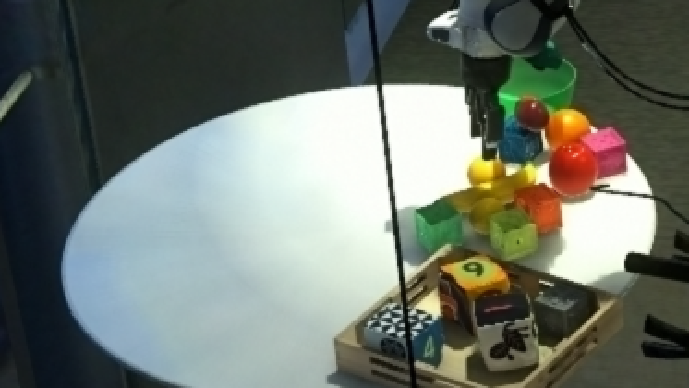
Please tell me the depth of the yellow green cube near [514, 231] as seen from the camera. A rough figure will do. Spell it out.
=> three hundred seventy-nine centimetres
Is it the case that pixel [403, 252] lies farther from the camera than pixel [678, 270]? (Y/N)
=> Y
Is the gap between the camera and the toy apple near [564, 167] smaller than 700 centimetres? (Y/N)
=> Y
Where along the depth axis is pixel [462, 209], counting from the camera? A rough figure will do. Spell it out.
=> three hundred ninety-three centimetres
